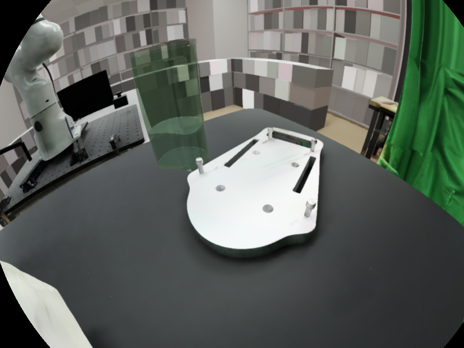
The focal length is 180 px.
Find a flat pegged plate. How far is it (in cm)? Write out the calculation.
Position in the image: (238, 199)
Endpoints: (189, 186), (317, 198)
Size in pixels = √((317 − 189)² + (198 − 186)²) = 129 px
True size ≈ 17.4 cm
Depth = focal length × true size ÷ size in pixels = 180 × 17.4 ÷ 129 = 24.3 cm
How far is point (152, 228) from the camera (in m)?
0.212
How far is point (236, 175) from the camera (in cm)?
25.8
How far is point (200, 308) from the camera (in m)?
0.140
